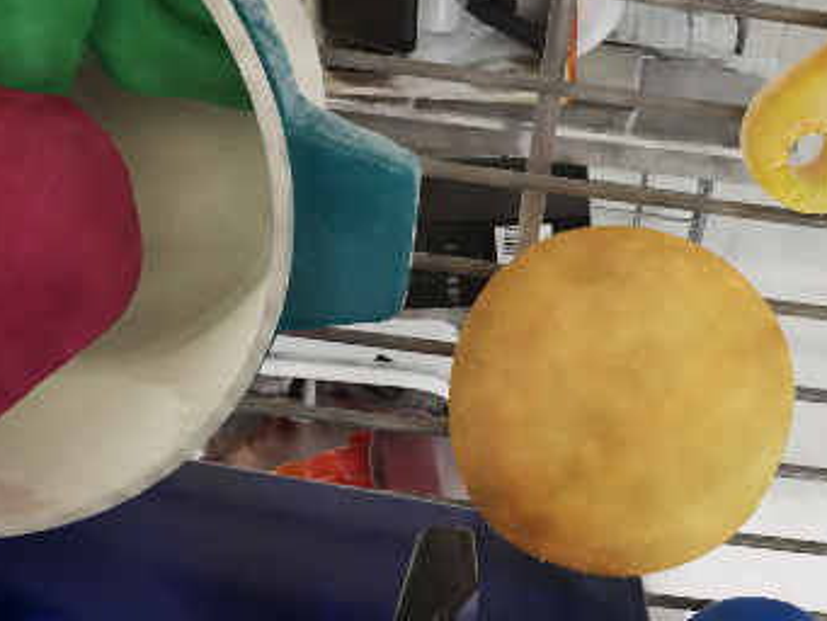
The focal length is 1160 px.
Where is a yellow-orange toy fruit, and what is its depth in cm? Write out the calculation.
Position in the image: (624, 411)
Edges: (570, 567), (670, 233)
Size in pixels = √((670 − 570)² + (567 − 233)²) = 349 px
Real size ≈ 6.1 cm
Depth = focal length × real size ÷ size in pixels = 1160 × 6.1 ÷ 349 = 20.3 cm
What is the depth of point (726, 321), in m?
0.197
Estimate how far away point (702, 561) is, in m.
1.168
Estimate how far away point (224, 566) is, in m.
0.221
